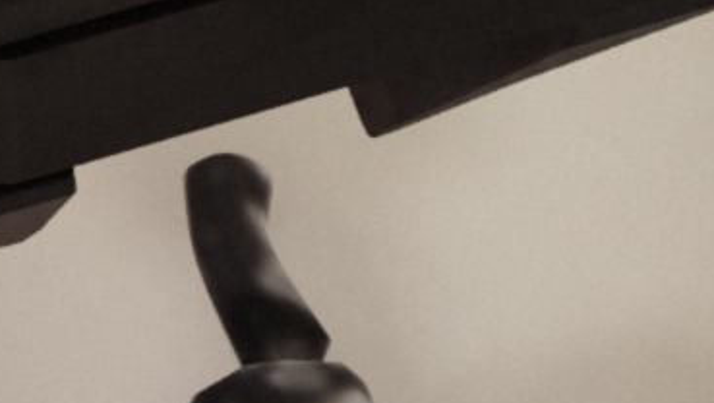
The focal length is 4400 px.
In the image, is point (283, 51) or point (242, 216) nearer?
point (283, 51)

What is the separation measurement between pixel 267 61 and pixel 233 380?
0.173 m

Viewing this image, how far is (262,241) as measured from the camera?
1.718 ft

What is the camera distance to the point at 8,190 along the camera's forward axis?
0.342 m

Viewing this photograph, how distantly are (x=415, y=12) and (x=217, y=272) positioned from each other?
0.182 meters

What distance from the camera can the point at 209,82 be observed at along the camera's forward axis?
0.340 meters

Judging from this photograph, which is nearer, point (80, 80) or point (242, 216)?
point (80, 80)

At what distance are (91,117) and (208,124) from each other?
0.011m

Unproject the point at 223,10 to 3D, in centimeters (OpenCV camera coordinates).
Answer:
(-1.0, -1.4, 33.0)

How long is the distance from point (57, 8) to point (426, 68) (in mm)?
81

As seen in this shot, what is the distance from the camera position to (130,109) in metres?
0.338

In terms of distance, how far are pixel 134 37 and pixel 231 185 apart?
0.199 meters

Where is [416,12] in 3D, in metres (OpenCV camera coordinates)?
(0.005, -0.015, 0.343)

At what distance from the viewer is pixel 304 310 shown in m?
0.520

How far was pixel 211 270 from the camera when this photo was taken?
52.2 cm

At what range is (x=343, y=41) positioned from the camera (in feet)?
1.122

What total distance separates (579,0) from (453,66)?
0.040 metres

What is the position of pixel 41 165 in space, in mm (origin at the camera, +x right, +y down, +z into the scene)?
(-24, -3, 340)

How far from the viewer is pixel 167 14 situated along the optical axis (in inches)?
12.73

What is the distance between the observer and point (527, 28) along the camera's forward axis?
1.142 feet
